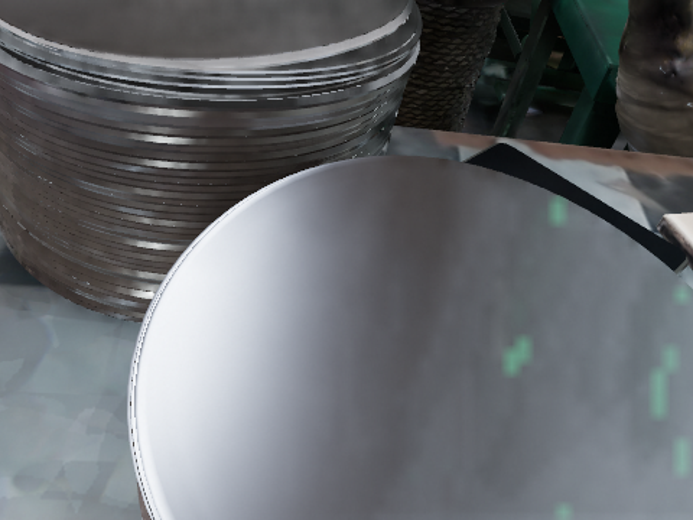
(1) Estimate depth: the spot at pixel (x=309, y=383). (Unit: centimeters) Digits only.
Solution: 21.5
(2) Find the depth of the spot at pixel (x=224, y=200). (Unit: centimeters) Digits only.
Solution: 30.6
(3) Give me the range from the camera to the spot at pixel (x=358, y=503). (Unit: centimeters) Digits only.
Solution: 18.7
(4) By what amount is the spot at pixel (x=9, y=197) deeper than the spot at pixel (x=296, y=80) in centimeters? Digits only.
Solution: 5.8
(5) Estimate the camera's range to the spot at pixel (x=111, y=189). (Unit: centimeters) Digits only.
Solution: 29.8
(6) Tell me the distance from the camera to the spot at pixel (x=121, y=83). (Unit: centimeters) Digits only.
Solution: 26.6
